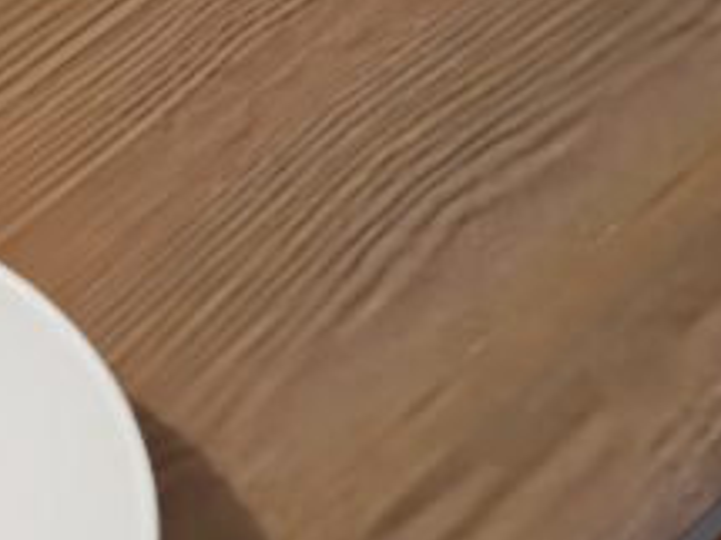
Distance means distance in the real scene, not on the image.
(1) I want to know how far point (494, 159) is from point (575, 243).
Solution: 2.7 cm
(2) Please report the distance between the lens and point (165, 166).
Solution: 84.4 cm
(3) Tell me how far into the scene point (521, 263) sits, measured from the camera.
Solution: 84.0 cm
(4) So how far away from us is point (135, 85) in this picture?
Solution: 85.5 cm
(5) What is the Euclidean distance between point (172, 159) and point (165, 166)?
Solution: 0.2 cm
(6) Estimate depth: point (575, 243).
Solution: 84.4 cm
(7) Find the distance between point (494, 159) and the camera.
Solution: 85.4 cm
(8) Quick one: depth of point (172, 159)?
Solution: 84.5 cm
